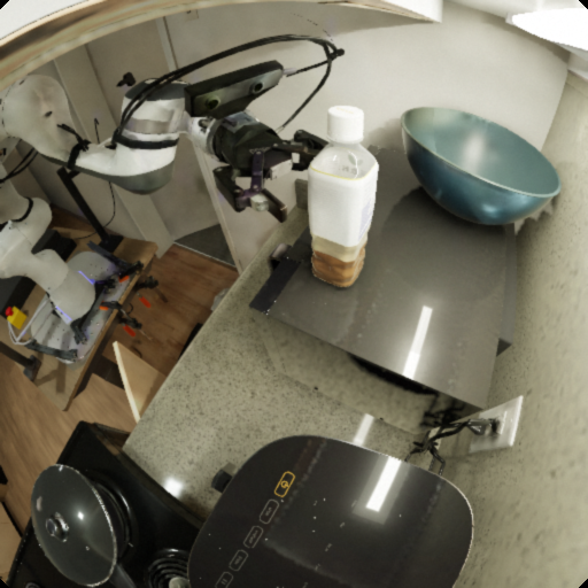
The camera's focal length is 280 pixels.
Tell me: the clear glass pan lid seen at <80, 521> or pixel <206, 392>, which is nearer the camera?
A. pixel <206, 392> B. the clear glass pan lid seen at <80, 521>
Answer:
B. the clear glass pan lid seen at <80, 521>
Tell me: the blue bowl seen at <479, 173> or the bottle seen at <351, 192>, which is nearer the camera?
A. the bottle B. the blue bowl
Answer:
A. the bottle
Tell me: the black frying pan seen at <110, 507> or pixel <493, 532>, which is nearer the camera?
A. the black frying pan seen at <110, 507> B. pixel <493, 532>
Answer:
B. pixel <493, 532>
